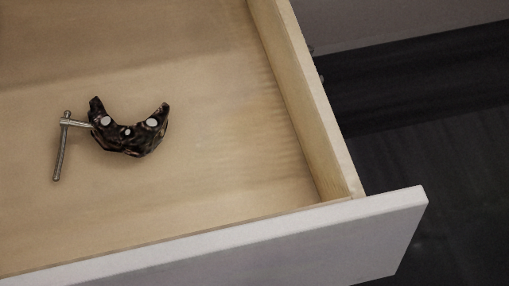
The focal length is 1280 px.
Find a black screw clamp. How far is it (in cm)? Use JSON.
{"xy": [137, 137], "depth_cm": 112.5}
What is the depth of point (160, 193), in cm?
112.4
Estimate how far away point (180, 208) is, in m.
1.118
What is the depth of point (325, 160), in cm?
109.7
